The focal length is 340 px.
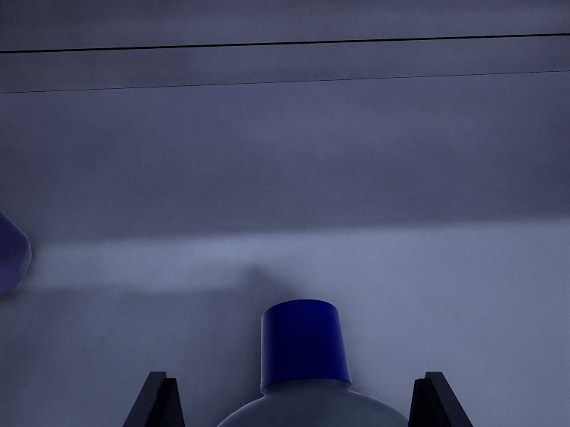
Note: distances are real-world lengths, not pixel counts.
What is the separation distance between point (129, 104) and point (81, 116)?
43 mm

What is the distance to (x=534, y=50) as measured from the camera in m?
0.335

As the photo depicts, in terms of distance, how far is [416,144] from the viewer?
28.4cm

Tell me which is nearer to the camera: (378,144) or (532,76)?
(378,144)

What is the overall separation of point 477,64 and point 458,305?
268 mm

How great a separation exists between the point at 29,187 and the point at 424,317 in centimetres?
28.9

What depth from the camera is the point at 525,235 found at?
22.6 centimetres

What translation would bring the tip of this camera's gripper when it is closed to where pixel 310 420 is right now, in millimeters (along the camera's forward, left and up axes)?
(23, -6, -19)

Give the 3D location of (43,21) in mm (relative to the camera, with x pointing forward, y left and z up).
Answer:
(289, 205, 163)

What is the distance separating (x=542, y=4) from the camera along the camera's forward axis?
30.2 cm

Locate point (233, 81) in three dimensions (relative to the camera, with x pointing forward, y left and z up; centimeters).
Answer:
(34.2, 5.2, 13.3)

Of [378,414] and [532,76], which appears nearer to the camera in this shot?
[378,414]

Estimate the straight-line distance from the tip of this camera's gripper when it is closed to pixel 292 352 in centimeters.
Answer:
4.3

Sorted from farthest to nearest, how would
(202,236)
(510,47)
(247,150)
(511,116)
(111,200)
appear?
(510,47), (511,116), (247,150), (111,200), (202,236)

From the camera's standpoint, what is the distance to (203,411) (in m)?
0.164

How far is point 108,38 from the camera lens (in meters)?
0.303

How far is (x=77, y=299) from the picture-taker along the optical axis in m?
0.200

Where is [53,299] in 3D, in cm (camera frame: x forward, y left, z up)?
(20.0, 13.6, -5.0)

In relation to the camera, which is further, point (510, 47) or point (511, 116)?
point (510, 47)

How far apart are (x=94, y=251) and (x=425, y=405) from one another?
210 mm

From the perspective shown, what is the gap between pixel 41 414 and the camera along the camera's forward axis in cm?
16.3

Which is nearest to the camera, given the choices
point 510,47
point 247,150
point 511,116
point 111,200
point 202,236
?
point 202,236

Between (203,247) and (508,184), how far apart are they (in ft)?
0.743

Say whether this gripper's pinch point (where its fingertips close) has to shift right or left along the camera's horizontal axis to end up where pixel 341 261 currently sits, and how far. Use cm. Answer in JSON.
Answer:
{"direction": "right", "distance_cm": 3.3}

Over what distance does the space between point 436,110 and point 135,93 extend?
28.8cm

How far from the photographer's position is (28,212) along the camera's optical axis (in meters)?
0.241

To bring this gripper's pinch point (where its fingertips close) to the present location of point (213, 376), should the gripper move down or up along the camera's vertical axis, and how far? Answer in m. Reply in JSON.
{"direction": "down", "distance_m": 0.030}
